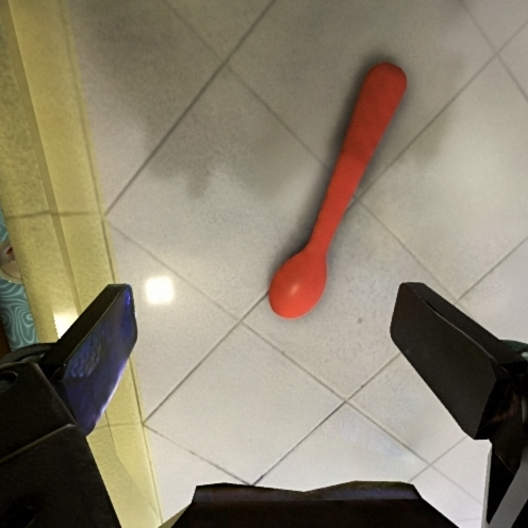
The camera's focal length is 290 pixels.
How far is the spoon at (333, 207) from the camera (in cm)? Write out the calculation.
Real size ≈ 15.5 cm
Endpoints: (283, 317), (398, 67)
Apparent size = √((398 − 283)² + (317 − 67)²) = 275 px
Depth = focal length × real size ÷ apparent size = 290 × 15.5 ÷ 275 = 16.3 cm
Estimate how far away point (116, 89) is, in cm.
15.2
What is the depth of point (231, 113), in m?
0.16
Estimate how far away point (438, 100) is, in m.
0.17
